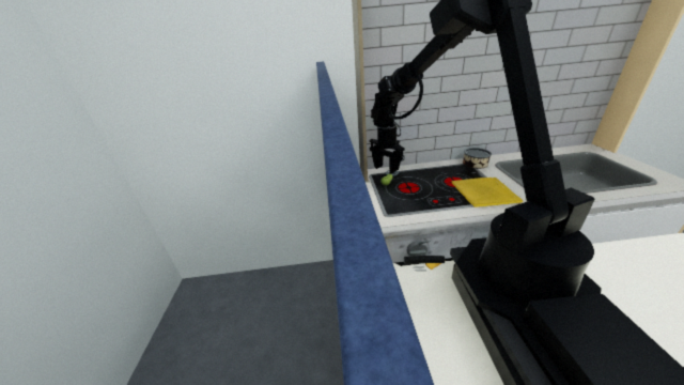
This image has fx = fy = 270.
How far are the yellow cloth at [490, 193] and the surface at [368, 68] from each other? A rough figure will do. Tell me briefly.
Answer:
About 16in apart.
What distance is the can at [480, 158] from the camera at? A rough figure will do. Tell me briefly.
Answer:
The can at [480, 158] sits about 28in away.
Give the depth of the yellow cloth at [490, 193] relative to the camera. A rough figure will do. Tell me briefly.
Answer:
24in or so.
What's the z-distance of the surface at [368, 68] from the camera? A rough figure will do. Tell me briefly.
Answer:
Close to 25in.
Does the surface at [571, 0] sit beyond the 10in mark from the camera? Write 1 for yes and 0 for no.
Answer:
1
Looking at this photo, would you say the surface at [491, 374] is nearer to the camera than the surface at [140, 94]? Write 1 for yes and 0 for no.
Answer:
1
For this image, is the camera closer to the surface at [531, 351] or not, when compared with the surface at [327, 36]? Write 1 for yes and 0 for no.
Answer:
1
